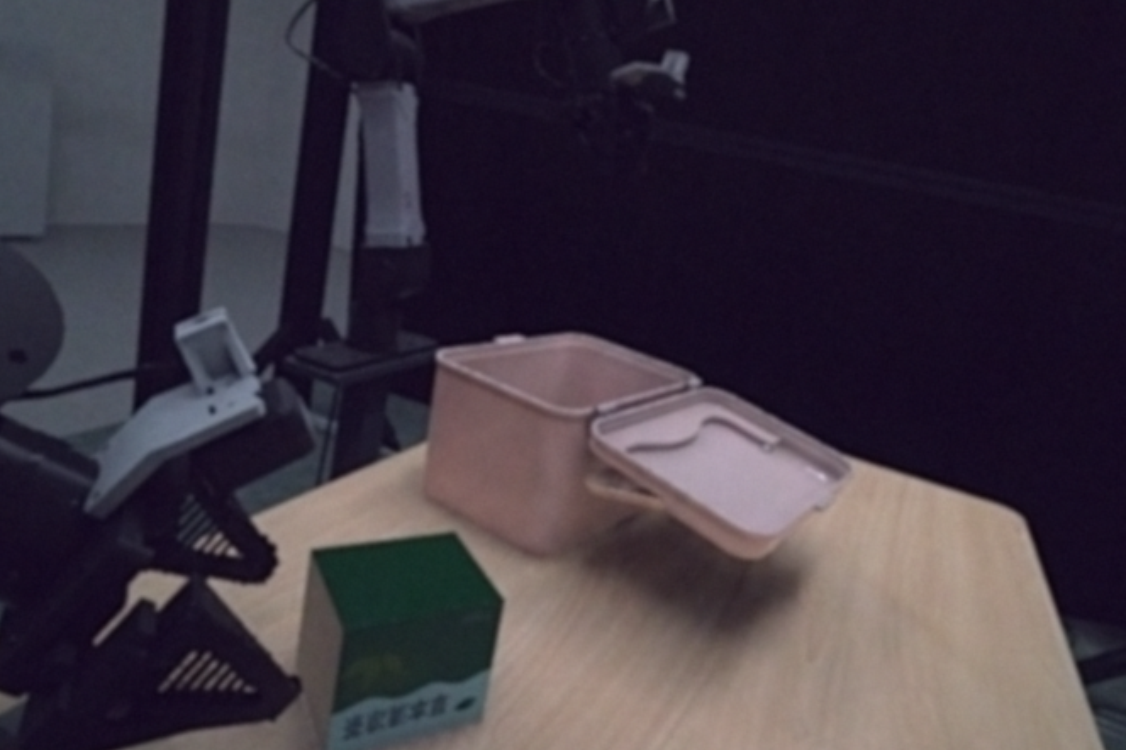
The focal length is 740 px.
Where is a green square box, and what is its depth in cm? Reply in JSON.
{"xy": [372, 693], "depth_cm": 36.1}
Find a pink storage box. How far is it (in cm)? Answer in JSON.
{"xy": [614, 435], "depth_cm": 57.2}
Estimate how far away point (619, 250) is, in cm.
209.7
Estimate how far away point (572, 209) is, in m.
2.156
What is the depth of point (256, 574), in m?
0.384
